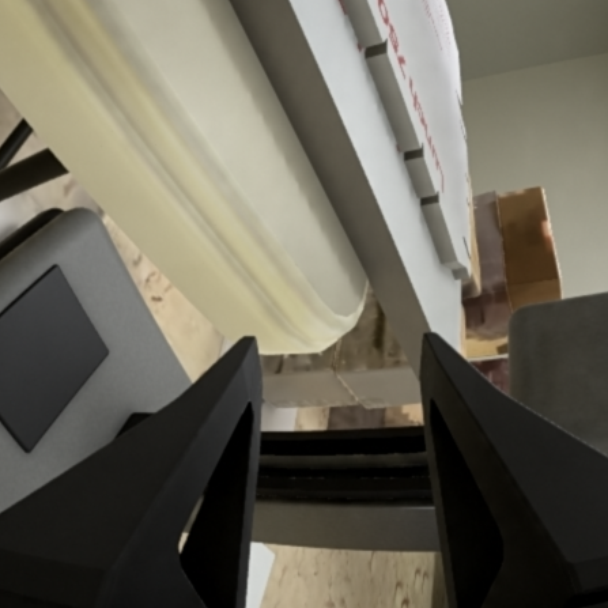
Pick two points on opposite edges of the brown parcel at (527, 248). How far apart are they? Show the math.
Actual size ~ 17.1 cm
Edge pixels: (503, 253), (553, 243)
Size in pixels = sqrt((553 - 503)**2 + (253 - 243)**2) = 51 px
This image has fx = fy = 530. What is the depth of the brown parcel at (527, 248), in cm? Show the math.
Distance = focal length * actual size / size in pixels = 530 * 17.1 / 51 = 177.7 cm
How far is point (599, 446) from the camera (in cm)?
32.7
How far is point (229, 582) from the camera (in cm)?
8.4
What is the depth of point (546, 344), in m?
0.409
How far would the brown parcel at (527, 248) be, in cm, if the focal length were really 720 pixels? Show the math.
Distance = focal length * actual size / size in pixels = 720 * 17.1 / 51 = 241.4 cm
